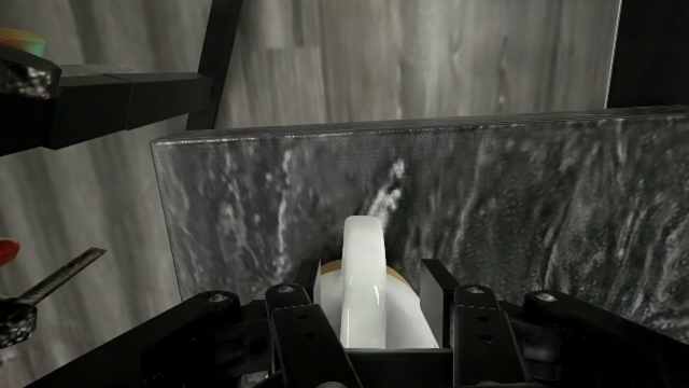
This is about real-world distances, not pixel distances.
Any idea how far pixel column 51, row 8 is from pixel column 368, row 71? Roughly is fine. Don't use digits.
thirty-six inches
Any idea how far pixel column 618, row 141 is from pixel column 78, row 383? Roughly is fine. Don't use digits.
ten inches
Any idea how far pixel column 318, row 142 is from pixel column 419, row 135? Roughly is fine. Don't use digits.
two inches
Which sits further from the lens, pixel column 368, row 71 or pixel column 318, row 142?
pixel column 368, row 71
